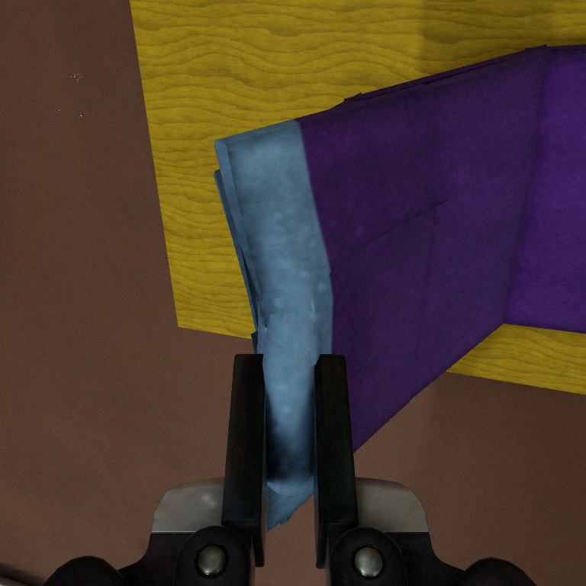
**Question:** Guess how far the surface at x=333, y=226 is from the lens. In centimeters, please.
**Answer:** 13.5 centimeters

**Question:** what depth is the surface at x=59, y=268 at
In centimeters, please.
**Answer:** 43.8 centimeters

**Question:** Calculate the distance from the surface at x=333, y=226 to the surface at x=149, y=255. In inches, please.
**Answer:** 11.6 inches

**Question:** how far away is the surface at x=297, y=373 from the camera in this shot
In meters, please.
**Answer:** 0.111 meters

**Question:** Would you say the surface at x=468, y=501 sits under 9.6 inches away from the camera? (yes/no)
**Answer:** no

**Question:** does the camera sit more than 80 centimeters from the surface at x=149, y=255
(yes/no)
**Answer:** no

